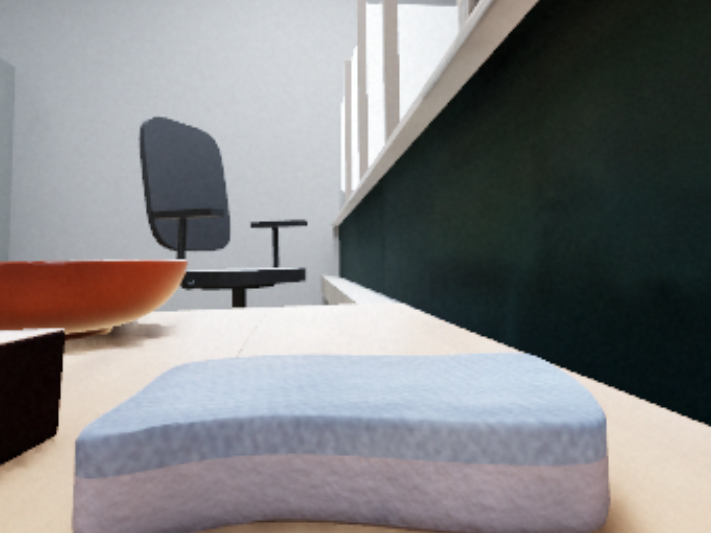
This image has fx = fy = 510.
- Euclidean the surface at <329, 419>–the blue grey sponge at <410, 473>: 1.8 cm
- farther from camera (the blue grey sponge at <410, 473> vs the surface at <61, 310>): the surface at <61, 310>
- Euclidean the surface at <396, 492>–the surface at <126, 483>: 4.8 cm
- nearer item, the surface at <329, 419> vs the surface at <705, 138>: the surface at <329, 419>
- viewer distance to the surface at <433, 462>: 9.5 cm
